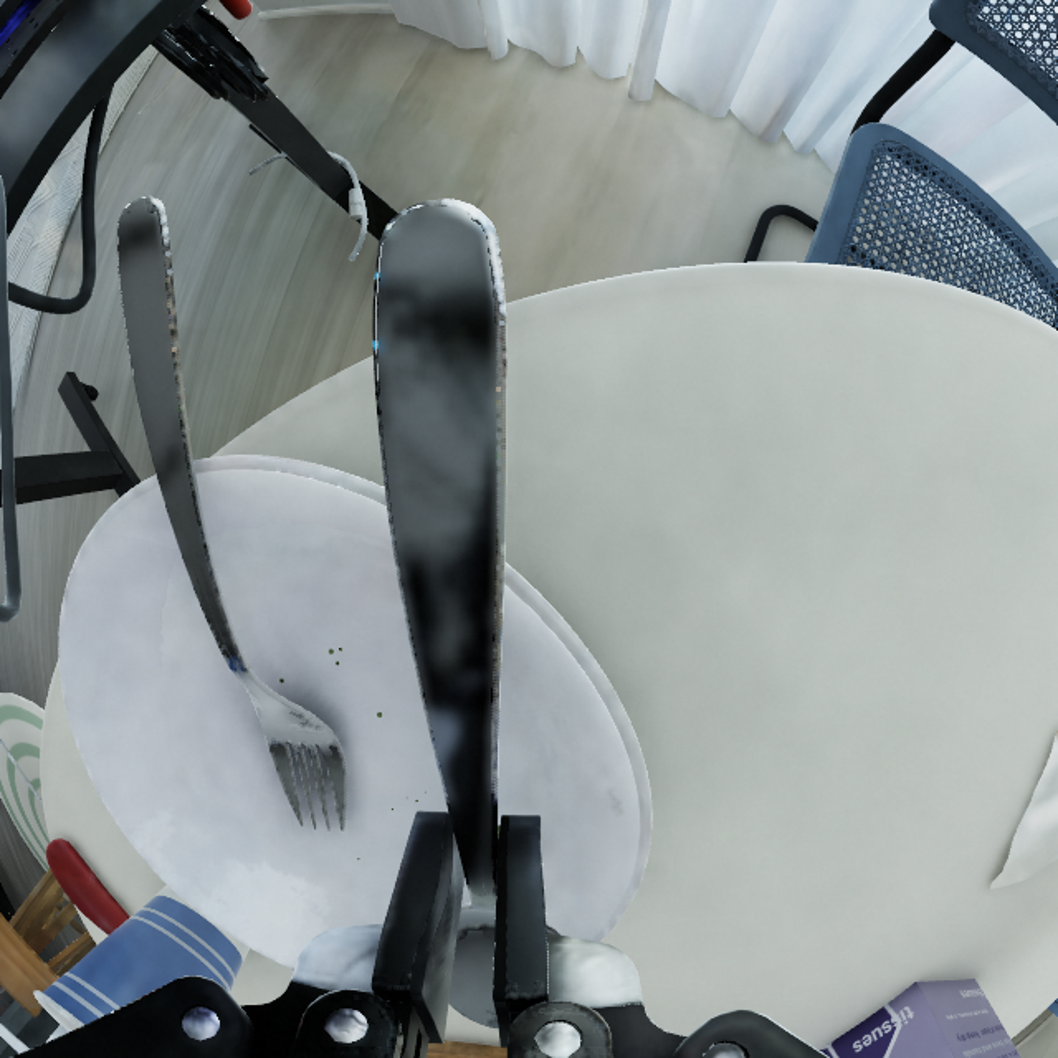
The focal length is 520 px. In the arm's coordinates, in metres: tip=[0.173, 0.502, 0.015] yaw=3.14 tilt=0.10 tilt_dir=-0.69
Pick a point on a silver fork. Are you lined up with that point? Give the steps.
Silver fork: at (141, 247)
Where the gripper would land: (514, 707)
Offset right in the image ≈ -0.067 m
Offset up in the image ≈ 0.115 m
Image right, in the arm's axes = (cos(yaw), sin(yaw)) = (cos(3.14), sin(3.14)) = (-1.000, 0.002)
Image up, in the arm's axes = (-sin(yaw), cos(yaw)) = (-0.002, -1.000)
Move = offset right × image right + offset up × image up = -0.067 × (-1.000, 0.002) + 0.115 × (-0.002, -1.000) = (0.067, -0.115) m
Goal = tip + move = (0.173, 0.502) + (0.067, -0.115) = (0.240, 0.387) m
Distance to move = √(0.067² + (-0.115)²) = 0.133 m
Lined up (within 0.02 m)? 0.133 ≥ 0.02, so no
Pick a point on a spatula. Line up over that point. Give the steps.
Spatula: at (61, 867)
Where the gripper would land: (514, 707)
Offset right in the image ≈ -0.330 m
Offset up in the image ≈ -0.199 m
Image right, in the arm's axes = (cos(yaw), sin(yaw)) = (cos(3.14), sin(3.14)) = (-1.000, 0.002)
Image up, in the arm's axes = (-sin(yaw), cos(yaw)) = (-0.002, -1.000)
Move = offset right × image right + offset up × image up = -0.330 × (-1.000, 0.002) + (-0.199) × (-0.002, -1.000) = (0.330, 0.198) m
Goal = tip + move = (0.173, 0.502) + (0.330, 0.198) = (0.503, 0.700) m
Distance to move = √(0.330² + 0.198²) = 0.385 m
Already lined up (within 0.02 m)? 0.385 ≥ 0.02, so no
